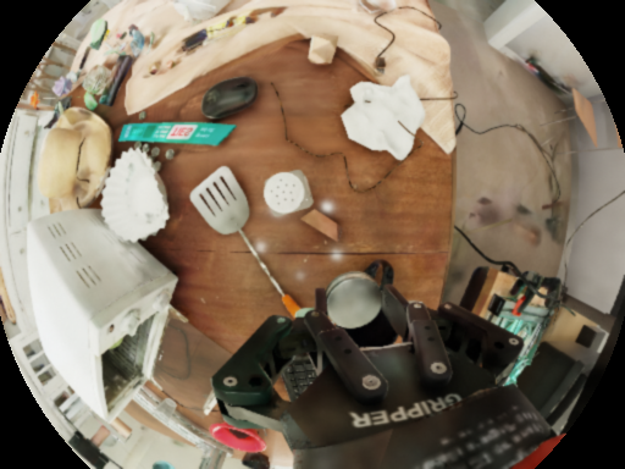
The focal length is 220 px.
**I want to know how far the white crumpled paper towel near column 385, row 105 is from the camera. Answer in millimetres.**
about 263 millimeters

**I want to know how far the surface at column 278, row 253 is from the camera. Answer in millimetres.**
about 324 millimeters

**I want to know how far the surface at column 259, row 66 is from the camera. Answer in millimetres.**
about 276 millimeters

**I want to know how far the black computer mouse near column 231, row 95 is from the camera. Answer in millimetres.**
about 258 millimeters

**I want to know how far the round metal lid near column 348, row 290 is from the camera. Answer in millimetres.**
about 152 millimeters

